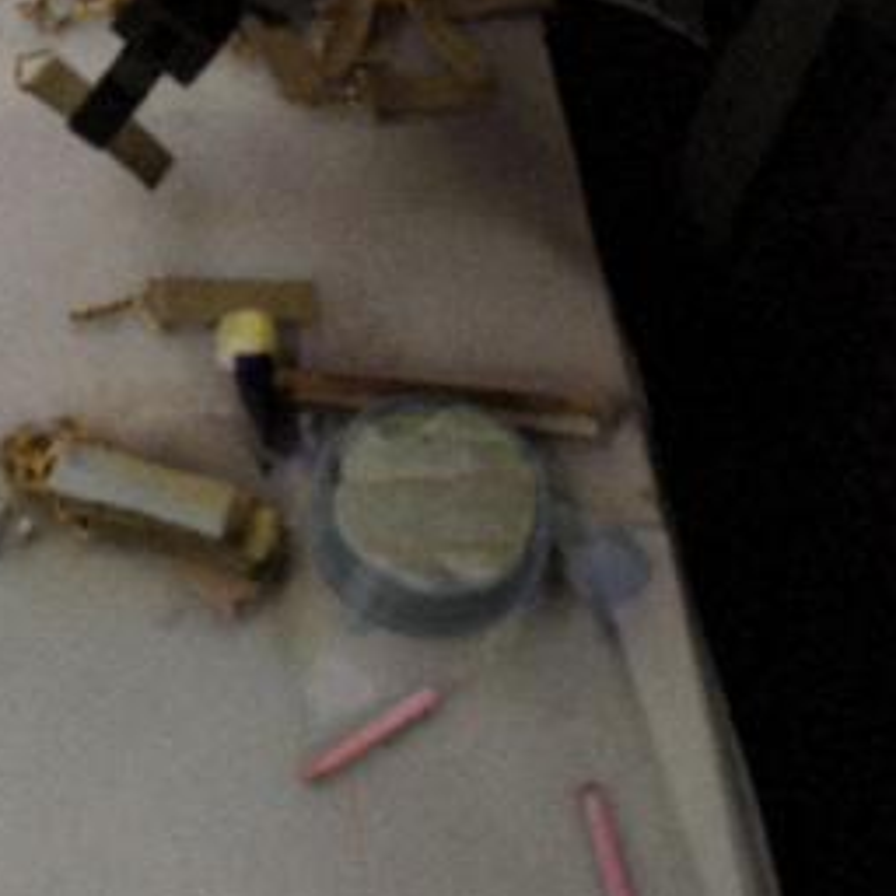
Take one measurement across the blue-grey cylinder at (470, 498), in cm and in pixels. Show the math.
Real span: about 13.5 cm
Opposite edges: (457, 399), (487, 625)
Span in pixels = sqrt((487 - 457)^2 + (625 - 399)^2) = 228 px
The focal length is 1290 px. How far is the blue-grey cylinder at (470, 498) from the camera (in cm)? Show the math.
Depth = focal length * real span / span in pixels = 1290 * 13.5 / 228 = 76.4 cm
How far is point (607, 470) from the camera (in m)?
0.83
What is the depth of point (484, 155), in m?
0.98
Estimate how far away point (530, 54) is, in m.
1.06
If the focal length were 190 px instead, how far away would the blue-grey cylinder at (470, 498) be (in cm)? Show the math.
Depth = focal length * real span / span in pixels = 190 * 13.5 / 228 = 11.2 cm
